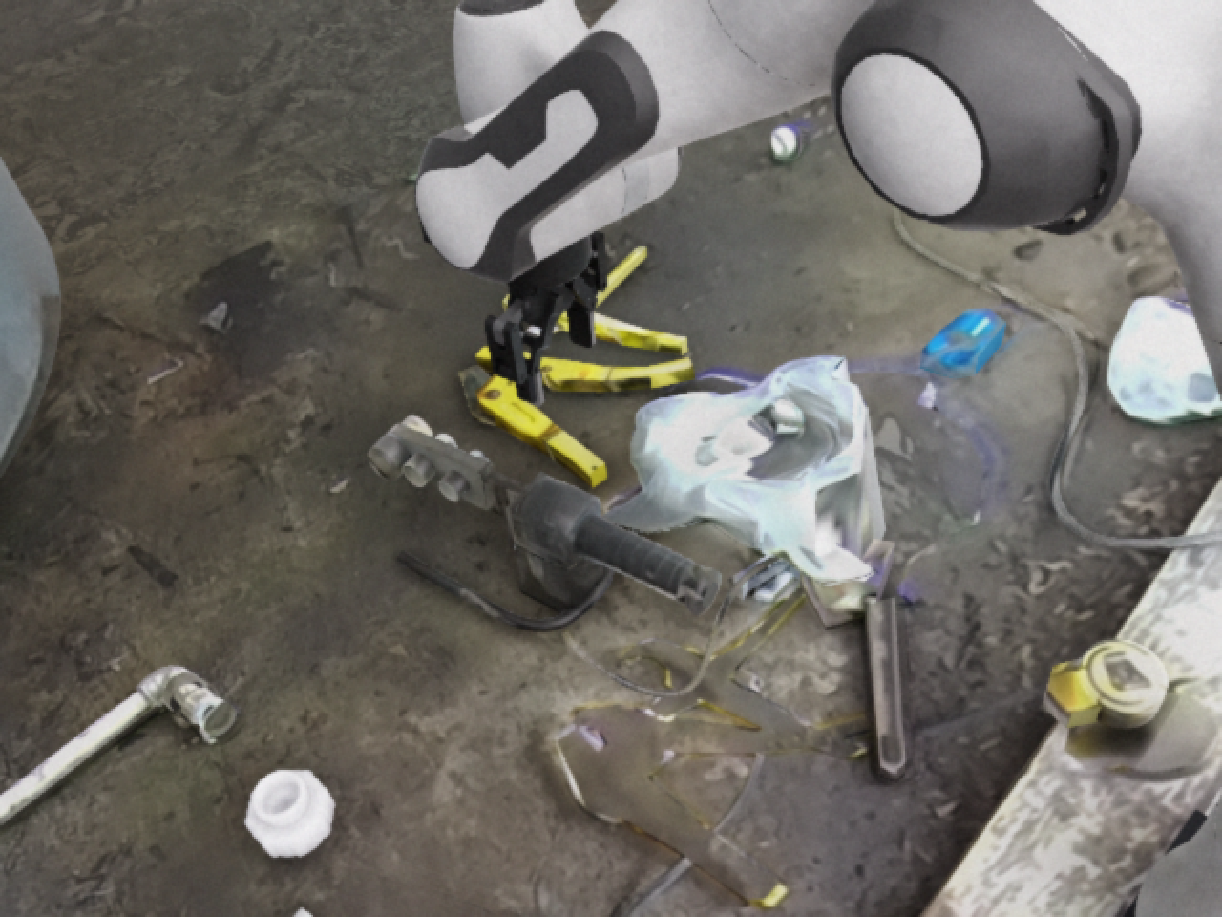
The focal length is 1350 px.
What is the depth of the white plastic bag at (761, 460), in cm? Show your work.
True span ≈ 17.5 cm
Endpoints: (738, 543), (791, 361)
Apparent span = sqrt((791 - 738)^2 + (543 - 361)^2) = 190 px
Depth = focal length * true span / apparent span = 1350 * 17.5 / 190 = 124.3 cm
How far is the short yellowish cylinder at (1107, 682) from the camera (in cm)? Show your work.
True span ≈ 8.3 cm
Endpoints: (1048, 681), (1168, 685)
Apparent span = sqrt((1168 - 1048)^2 + (685 - 681)^2) = 120 px
Depth = focal length * true span / apparent span = 1350 * 8.3 / 120 = 93.4 cm
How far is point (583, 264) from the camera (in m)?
1.020
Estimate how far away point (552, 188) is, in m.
0.744
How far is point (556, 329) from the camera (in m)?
1.399
